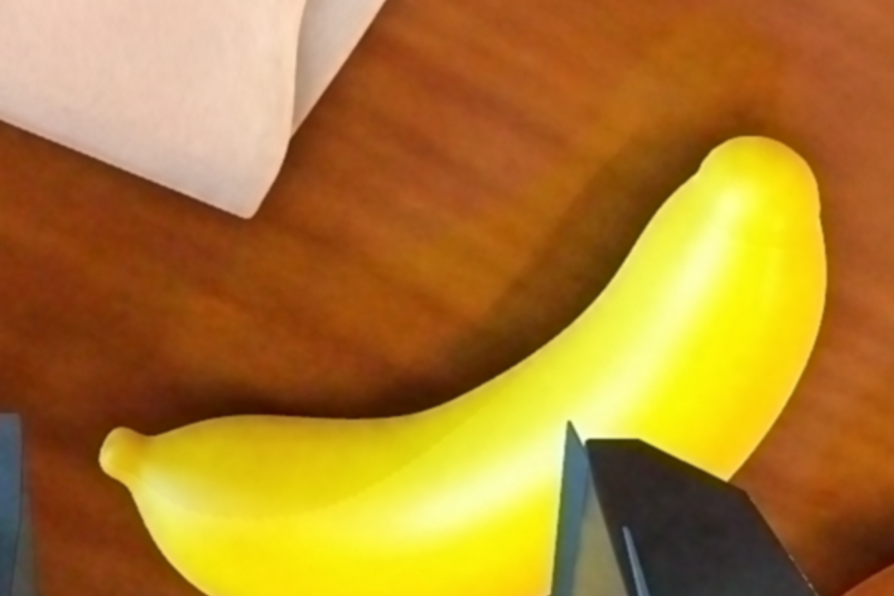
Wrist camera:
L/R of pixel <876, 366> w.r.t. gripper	Right
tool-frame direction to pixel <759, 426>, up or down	Down
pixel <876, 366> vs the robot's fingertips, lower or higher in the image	Higher
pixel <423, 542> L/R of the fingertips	Right
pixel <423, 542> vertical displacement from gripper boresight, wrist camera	Down: 0.042 meters
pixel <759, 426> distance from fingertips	0.066 meters
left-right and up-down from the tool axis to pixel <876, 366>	Right: 0.071 meters, then down: 0.033 meters
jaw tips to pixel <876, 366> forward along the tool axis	0.064 meters
